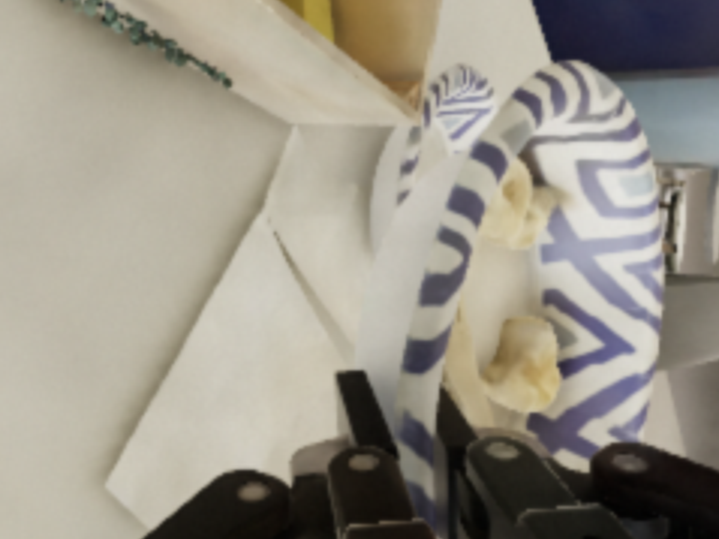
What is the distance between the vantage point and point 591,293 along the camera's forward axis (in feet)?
0.813

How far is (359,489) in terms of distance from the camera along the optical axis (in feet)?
0.380

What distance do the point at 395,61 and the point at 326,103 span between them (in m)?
0.035

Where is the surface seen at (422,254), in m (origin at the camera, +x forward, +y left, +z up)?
(0.158, -0.013, 0.004)

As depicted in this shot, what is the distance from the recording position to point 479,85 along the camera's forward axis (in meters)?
0.385

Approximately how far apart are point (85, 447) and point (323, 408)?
0.140 meters

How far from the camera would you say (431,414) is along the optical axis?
0.452ft

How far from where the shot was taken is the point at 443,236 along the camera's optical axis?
5.48 inches

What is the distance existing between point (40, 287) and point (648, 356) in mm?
193

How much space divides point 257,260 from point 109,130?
0.288ft

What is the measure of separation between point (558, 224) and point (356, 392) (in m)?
0.113

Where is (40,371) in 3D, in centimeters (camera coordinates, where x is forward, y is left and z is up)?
(21.2, 9.7, -3.0)

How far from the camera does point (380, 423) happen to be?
0.467 feet

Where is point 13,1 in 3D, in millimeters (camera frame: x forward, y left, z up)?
(184, 97, 75)

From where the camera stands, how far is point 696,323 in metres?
1.522

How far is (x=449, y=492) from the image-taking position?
136 millimetres

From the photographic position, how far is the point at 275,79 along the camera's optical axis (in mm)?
245
